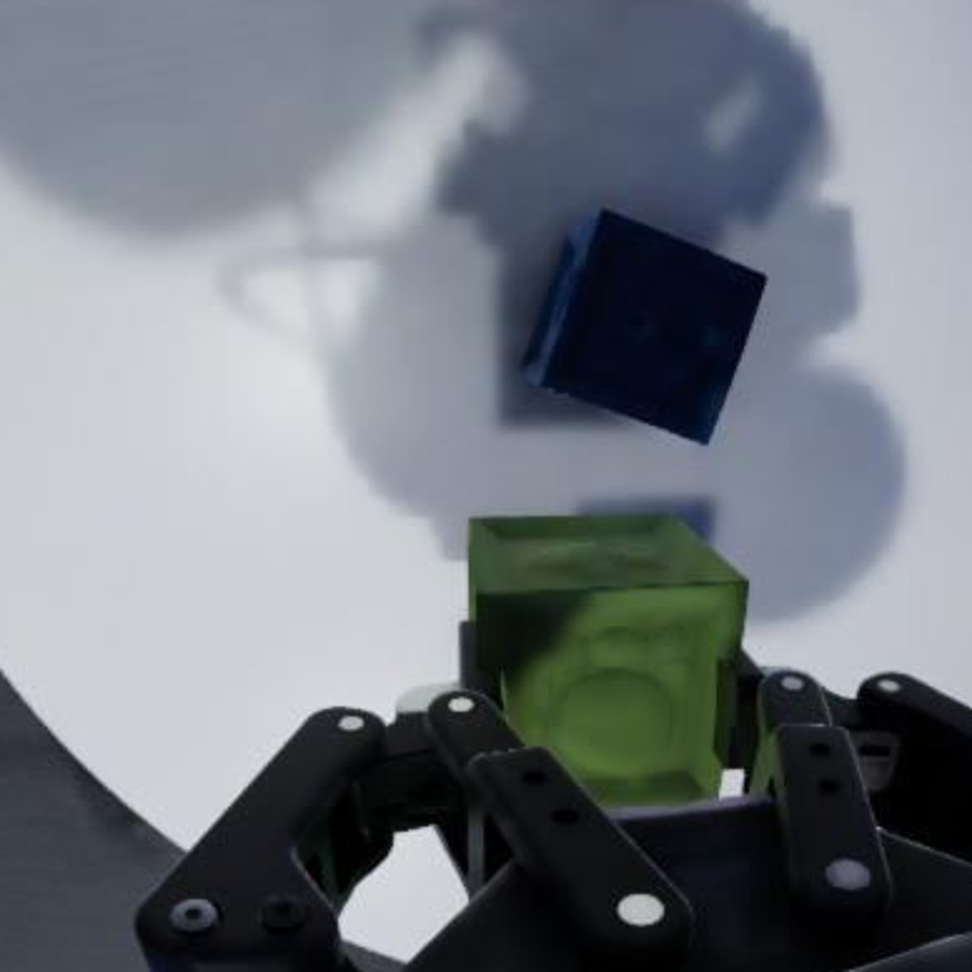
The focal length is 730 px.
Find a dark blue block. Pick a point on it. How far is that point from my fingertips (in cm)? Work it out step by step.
Where the fingertips would meet: pixel (584, 648), depth ≈ 16.9 cm
Dark blue block: pixel (610, 326), depth ≈ 20.4 cm
Forward = object depth - fingertip depth = 20.4 - 16.9 = 3.5 cm
Right of the fingertips ≈ 1.3 cm
Down from the fingertips ≈ -8.3 cm
Straight-line distance = √(forward² + right² + down²) = √(3.5² + 1.3² + (-8.3)²) = 9.1 cm
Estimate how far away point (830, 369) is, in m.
0.262
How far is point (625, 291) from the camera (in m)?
0.202
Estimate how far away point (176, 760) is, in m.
0.283
